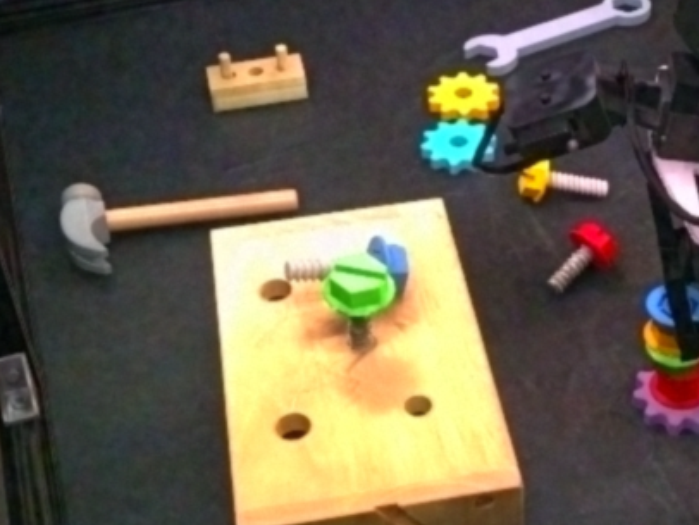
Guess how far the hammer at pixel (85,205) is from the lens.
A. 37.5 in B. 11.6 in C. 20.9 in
A
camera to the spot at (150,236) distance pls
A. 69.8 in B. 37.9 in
B
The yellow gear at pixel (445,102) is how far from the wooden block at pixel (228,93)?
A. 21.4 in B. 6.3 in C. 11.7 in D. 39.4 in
B
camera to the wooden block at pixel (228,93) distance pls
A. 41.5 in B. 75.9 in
A
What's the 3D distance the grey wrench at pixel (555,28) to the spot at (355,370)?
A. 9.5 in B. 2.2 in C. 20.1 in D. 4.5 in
C
